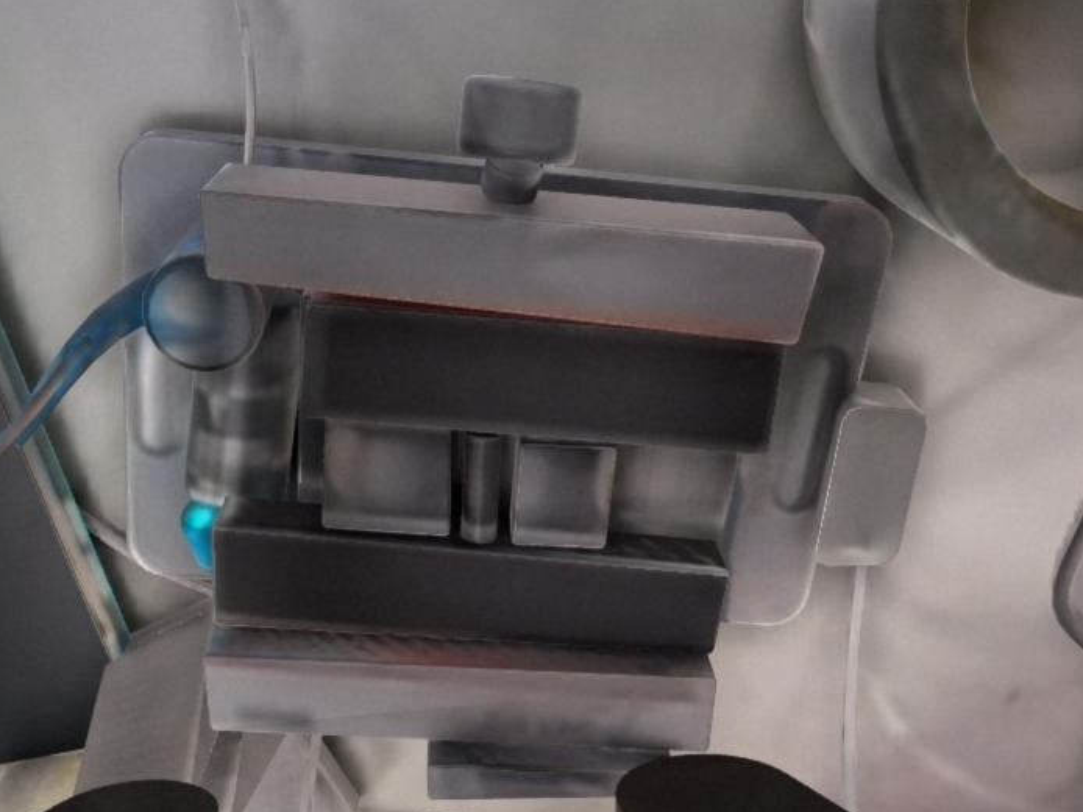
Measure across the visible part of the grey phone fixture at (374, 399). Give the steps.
True span ~ 17.0 cm
Edge pixels: (111, 296), (814, 572)
Span in the image = sqrt((814 - 111)**2 + (572 - 296)**2) = 755 px
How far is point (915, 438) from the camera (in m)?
0.281
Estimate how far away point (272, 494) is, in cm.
27.0
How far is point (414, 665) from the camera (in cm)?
24.6
